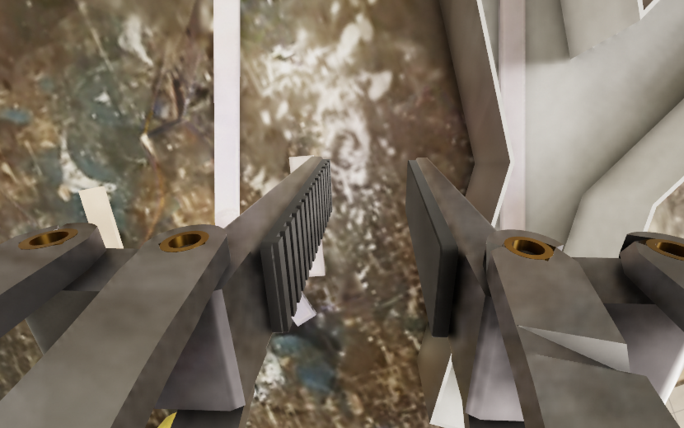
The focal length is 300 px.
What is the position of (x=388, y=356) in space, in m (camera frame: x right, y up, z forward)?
(0.033, -0.097, 0.211)

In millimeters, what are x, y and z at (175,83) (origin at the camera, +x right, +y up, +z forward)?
(-106, 84, 200)

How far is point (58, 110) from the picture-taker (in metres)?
0.212

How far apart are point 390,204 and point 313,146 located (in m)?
0.063

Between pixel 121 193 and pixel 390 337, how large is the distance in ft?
0.672

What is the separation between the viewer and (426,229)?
0.065 meters

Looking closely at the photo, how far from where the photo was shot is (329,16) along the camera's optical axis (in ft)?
0.595

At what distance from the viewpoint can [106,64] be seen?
0.667ft

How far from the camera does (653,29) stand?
0.511ft

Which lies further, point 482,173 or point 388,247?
point 388,247

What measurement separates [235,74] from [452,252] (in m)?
0.189

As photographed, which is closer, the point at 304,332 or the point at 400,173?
the point at 400,173

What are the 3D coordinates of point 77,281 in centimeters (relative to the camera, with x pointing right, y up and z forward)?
(-3.5, -0.9, 4.5)

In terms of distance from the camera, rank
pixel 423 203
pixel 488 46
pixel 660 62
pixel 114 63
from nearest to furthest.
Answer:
pixel 423 203
pixel 488 46
pixel 660 62
pixel 114 63

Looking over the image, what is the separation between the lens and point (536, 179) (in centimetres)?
17.7

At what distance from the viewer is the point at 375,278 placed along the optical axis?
8.01 inches

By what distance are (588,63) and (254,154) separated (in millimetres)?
214

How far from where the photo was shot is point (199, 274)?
0.037 m

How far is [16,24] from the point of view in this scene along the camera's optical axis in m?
0.206

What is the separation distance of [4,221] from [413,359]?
0.294 meters

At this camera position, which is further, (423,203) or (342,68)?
(342,68)

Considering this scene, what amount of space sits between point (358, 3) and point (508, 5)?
0.089m

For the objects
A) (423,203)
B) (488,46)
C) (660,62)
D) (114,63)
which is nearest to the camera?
(423,203)
